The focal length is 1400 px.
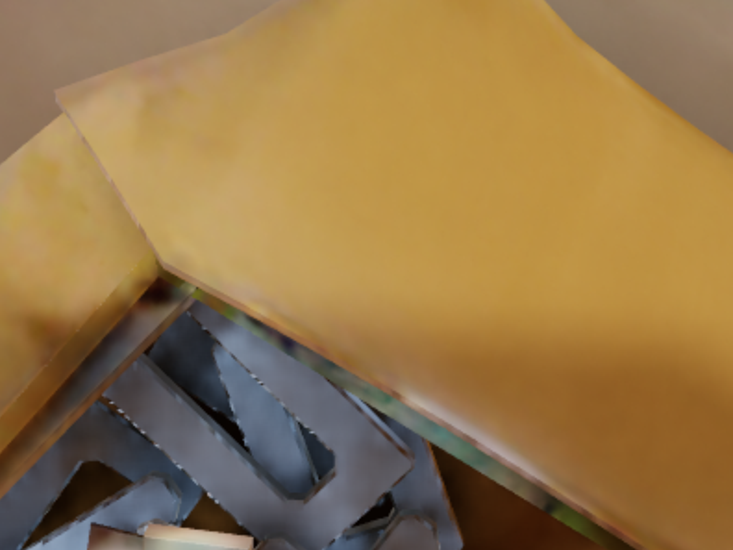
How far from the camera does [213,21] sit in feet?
0.813

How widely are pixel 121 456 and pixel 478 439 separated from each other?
0.100 metres

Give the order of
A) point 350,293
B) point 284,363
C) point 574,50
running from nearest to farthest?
point 350,293, point 574,50, point 284,363

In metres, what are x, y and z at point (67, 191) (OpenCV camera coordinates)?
(-0.038, -0.011, 0.180)

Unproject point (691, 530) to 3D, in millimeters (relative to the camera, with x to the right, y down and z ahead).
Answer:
(39, 31, 169)

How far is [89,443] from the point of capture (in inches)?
9.80

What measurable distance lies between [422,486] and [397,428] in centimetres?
1.1

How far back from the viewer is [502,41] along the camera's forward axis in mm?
192

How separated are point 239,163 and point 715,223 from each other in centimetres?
6.9

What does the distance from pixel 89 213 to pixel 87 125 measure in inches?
0.44

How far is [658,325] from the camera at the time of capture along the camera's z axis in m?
0.185

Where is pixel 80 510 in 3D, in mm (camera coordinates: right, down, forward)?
(-52, 43, 256)

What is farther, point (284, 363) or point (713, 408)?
point (284, 363)

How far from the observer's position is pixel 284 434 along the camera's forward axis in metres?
0.242

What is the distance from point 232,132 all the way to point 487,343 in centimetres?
4.1

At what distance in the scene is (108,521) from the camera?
24.6 centimetres

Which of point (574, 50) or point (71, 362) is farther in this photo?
point (574, 50)

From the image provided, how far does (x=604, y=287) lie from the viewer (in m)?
0.185

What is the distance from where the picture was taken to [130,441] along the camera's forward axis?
0.816 feet

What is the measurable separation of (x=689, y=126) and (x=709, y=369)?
0.040 metres

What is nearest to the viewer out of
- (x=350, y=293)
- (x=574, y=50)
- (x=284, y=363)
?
(x=350, y=293)

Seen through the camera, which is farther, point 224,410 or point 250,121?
point 224,410

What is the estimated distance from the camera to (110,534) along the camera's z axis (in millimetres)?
232
